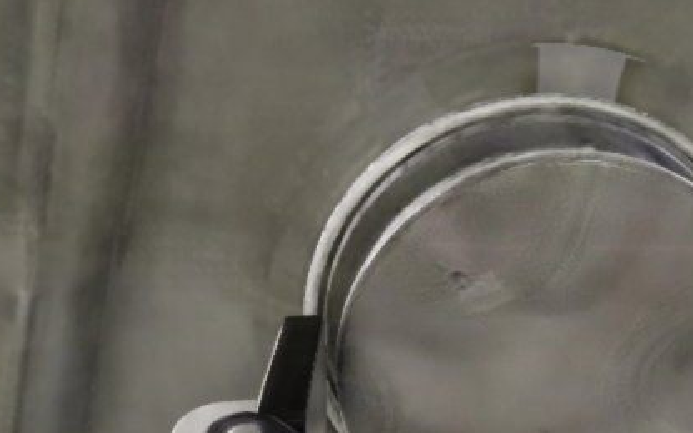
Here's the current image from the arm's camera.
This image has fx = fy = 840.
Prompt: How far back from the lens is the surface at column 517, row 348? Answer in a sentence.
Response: The estimated depth of the surface at column 517, row 348 from the camera is 15.0 centimeters.

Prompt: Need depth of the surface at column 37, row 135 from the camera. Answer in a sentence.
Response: The surface at column 37, row 135 sits 15.2 centimeters from the camera.

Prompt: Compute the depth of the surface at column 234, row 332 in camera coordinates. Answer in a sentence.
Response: The image puts the surface at column 234, row 332 at a depth of 18.4 centimeters.

